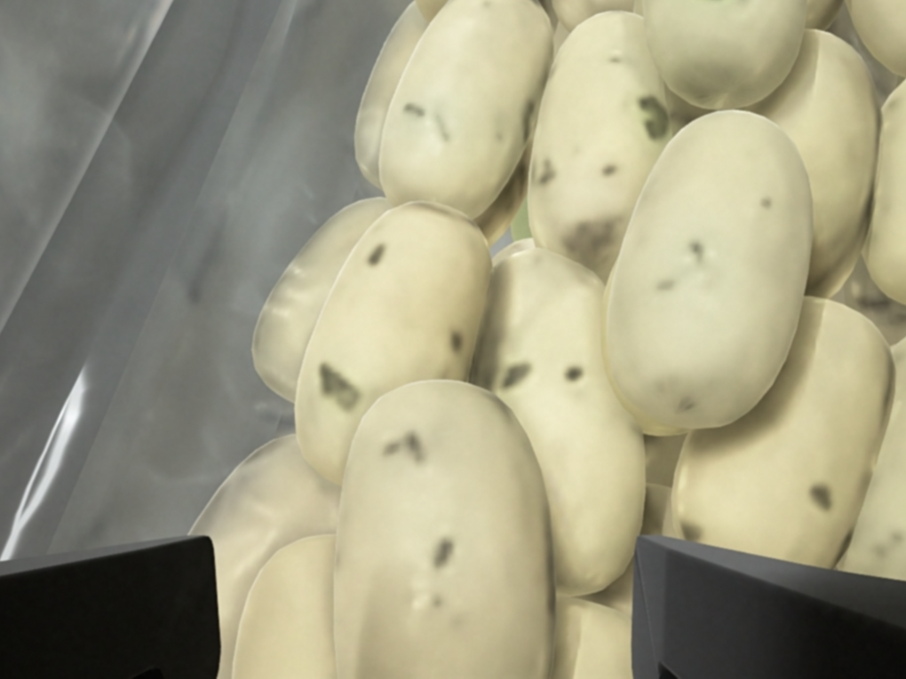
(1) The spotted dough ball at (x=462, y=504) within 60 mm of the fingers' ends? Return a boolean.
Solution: True
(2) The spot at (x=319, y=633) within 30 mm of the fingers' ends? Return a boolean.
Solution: False
